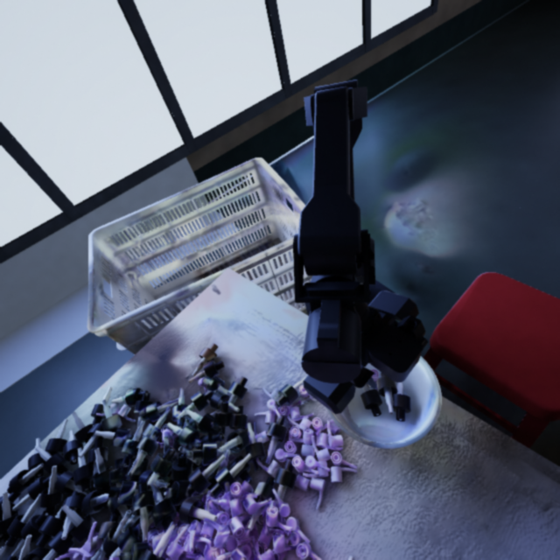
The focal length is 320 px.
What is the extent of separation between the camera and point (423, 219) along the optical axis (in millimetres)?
1334

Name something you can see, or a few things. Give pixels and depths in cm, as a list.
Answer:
- white crate [272, 272]: 90.0 cm

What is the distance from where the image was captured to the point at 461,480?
1.468 ft

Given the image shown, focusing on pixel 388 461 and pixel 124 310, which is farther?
pixel 124 310

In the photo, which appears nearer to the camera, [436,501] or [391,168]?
[436,501]

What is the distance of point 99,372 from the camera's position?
3.952ft

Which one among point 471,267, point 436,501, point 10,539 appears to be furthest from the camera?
point 471,267

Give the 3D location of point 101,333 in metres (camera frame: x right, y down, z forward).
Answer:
(-0.451, 0.136, 0.809)

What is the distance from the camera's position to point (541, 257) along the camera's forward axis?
3.620 ft

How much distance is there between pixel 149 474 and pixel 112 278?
28.24 inches

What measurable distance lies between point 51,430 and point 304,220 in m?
1.25

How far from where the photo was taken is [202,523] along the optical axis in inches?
17.96

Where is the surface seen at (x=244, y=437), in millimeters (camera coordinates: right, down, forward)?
(-57, 251, 513)

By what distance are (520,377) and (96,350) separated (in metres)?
1.37

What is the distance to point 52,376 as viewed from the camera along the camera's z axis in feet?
4.07

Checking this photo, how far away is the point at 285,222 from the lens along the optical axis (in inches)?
46.83

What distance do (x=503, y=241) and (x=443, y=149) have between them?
66.2 centimetres

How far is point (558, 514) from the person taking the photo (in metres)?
0.41
